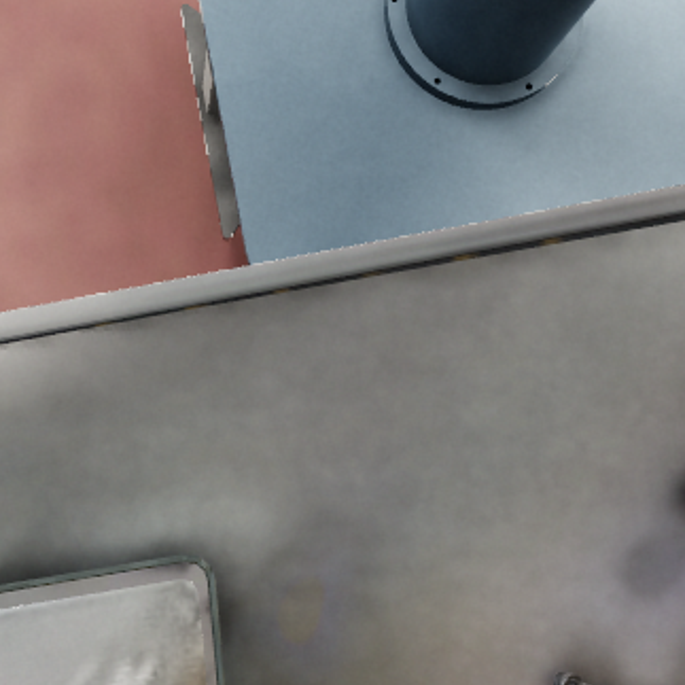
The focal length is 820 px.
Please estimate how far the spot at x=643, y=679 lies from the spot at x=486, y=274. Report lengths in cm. Approx. 13.9cm.
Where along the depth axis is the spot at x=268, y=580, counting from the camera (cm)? Approx. 25.0cm.
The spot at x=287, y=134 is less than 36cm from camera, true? No.
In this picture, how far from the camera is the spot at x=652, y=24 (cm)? Approx. 96.0cm.
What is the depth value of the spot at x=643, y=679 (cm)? Approx. 27.1cm.
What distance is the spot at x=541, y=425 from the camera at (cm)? Approx. 28.3cm.
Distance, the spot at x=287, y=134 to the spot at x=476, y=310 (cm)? Approx. 59.9cm.
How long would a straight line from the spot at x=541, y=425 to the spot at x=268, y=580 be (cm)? Approx. 10.1cm.
